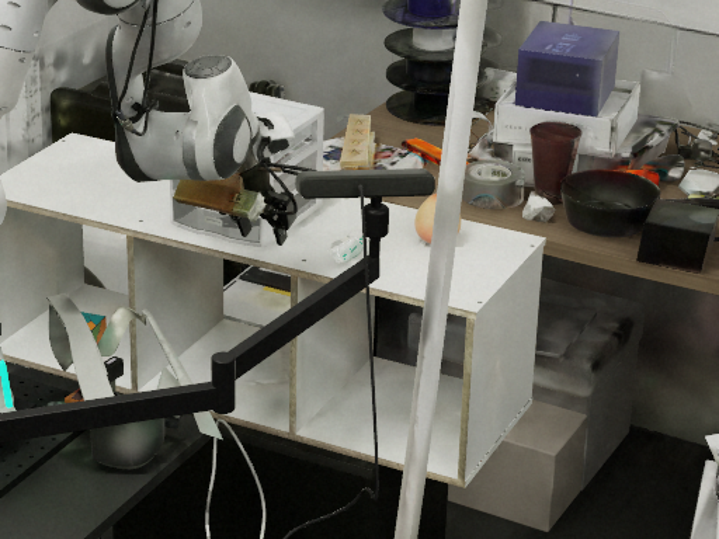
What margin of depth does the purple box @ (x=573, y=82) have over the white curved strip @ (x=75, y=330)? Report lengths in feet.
~2.7 feet
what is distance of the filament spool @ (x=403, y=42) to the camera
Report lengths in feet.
~12.0 feet
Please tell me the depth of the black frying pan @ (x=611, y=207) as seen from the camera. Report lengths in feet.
~10.9 feet
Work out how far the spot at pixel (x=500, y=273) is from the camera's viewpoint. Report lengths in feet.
~9.5 feet
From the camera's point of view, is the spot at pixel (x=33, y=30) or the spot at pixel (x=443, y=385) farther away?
the spot at pixel (x=443, y=385)
